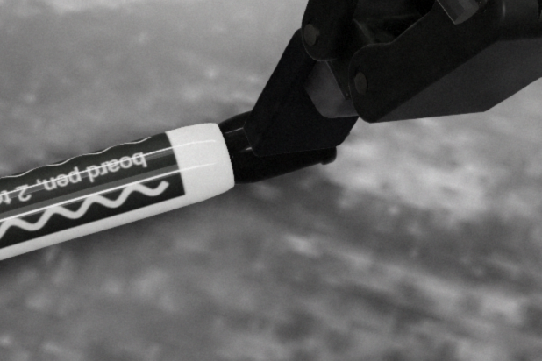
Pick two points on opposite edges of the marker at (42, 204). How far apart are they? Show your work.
Actual size ≈ 1.7 cm
Opposite edges: (32, 169), (54, 244)
Size in the image = √((54 - 32)² + (244 - 169)²) = 78 px
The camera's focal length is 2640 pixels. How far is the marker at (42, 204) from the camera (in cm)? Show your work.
Depth = focal length × actual size / size in the image = 2640 × 1.7 / 78 = 57.5 cm
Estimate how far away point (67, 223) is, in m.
0.586
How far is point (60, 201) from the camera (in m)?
0.584
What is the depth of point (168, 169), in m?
0.587
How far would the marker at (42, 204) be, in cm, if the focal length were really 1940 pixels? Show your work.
Depth = focal length × actual size / size in the image = 1940 × 1.7 / 78 = 42.3 cm
